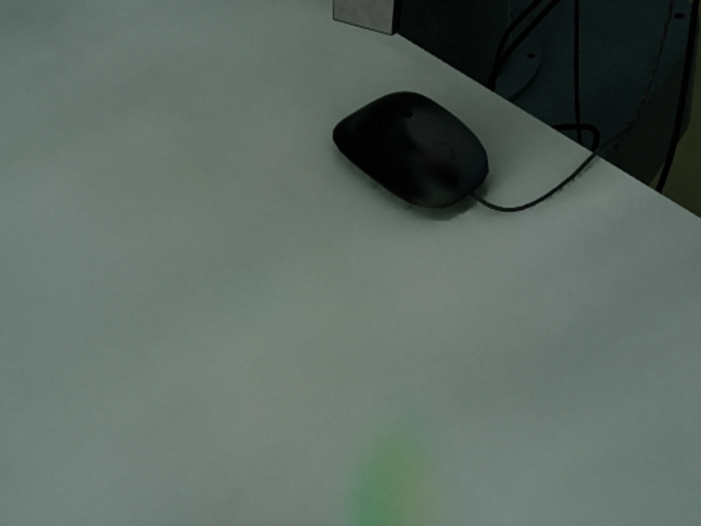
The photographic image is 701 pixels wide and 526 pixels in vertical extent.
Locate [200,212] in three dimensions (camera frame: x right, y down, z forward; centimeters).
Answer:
(-9.4, -3.2, 84.7)

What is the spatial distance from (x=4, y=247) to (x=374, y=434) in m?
0.281

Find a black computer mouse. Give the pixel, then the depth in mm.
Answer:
[407,133], 824 mm

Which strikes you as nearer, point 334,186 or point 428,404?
point 428,404

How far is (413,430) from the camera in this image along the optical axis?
0.707 m

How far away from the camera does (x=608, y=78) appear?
5.007 feet

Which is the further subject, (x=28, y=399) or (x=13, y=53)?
(x=13, y=53)

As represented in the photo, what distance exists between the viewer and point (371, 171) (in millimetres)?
840

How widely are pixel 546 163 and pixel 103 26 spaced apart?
0.364 m

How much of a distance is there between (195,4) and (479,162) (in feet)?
1.008

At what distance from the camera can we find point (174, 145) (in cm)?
89.9

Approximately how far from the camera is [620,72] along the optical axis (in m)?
1.531

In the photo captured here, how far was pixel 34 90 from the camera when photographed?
960mm

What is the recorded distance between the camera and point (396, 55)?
0.949 m

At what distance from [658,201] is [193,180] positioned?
11.41 inches

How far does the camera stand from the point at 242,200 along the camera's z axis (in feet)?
2.795

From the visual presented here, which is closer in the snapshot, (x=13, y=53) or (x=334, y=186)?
(x=334, y=186)

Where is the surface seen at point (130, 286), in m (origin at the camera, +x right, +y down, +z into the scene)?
(-0.130, 0.014, 0.805)
